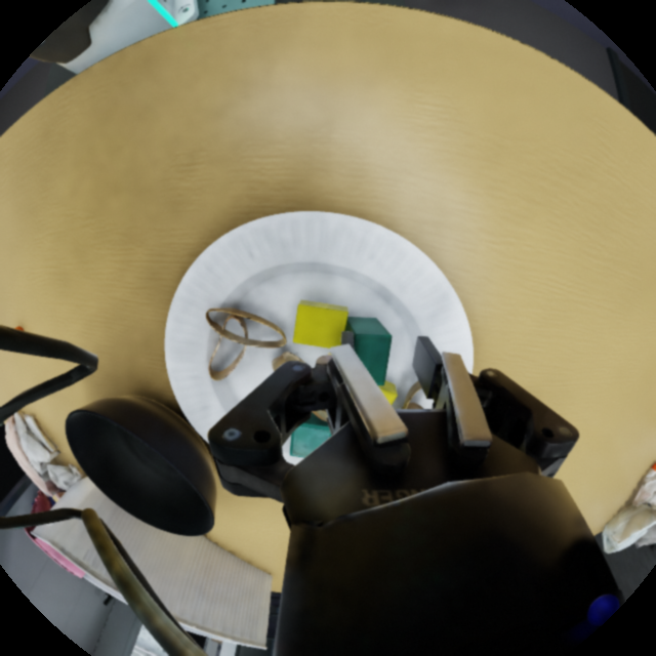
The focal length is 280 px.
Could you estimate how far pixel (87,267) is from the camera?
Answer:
0.183 m
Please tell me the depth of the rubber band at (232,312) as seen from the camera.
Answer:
0.175 m
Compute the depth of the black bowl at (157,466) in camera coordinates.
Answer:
0.255 m
